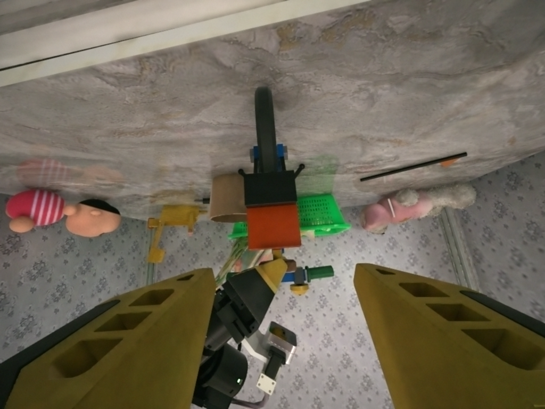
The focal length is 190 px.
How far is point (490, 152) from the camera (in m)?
0.37
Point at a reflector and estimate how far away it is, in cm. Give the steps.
Pixel: (274, 235)
Endpoints: (247, 229), (299, 225)
Size in pixels = √((299 − 247)² + (229 − 225)²) = 52 px
Real size ≈ 3.4 cm
Depth = focal length × real size / size in pixels = 190 × 3.4 / 52 = 12.4 cm
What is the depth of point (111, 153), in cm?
28.1
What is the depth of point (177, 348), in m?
0.06
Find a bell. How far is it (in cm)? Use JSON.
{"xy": [302, 287], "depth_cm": 35.3}
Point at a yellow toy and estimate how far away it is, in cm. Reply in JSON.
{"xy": [173, 216], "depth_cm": 56.4}
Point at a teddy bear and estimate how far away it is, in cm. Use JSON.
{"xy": [396, 213], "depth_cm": 59.6}
